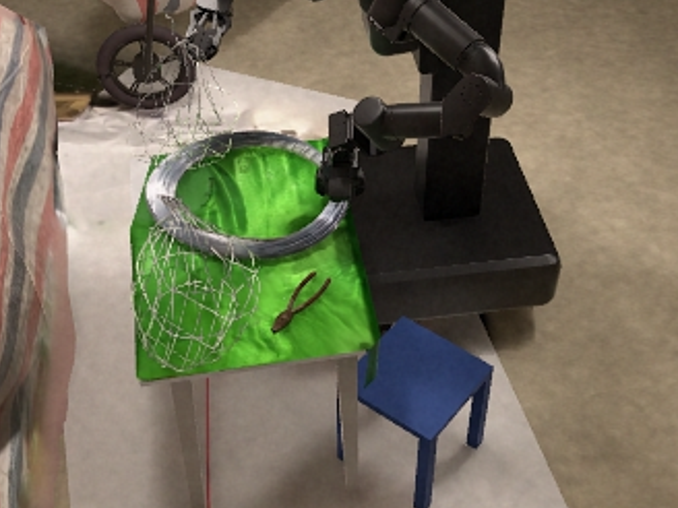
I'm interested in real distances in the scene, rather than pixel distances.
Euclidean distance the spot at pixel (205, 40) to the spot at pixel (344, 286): 0.66 m
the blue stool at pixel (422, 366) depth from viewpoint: 2.34 m
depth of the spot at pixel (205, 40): 2.31 m
